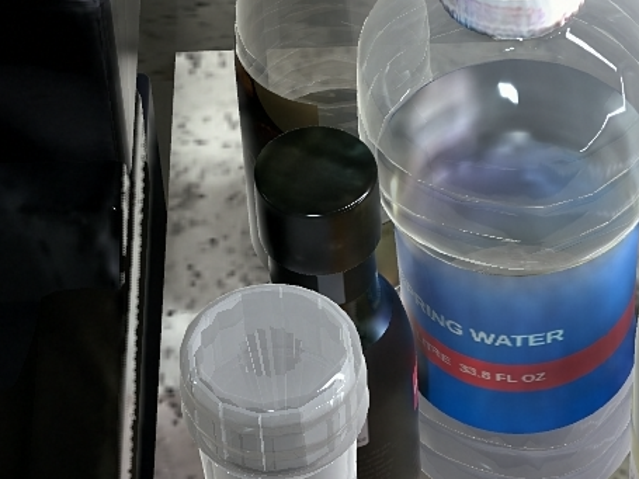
<question>I need to know: is pixel (231,156) over 30 inches from the camera?</question>
<answer>yes</answer>
<question>How much distance separates the camera from pixel (59,335)?</question>
<answer>From the lens, pixel (59,335) is about 41.8 inches away.</answer>
<question>Depth estimate for pixel (506,10), please.</question>
<answer>The estimated depth of pixel (506,10) from the camera is 36.9 inches.</answer>
<question>Is pixel (69,125) in excess of 90 inches from the lens?</question>
<answer>no</answer>
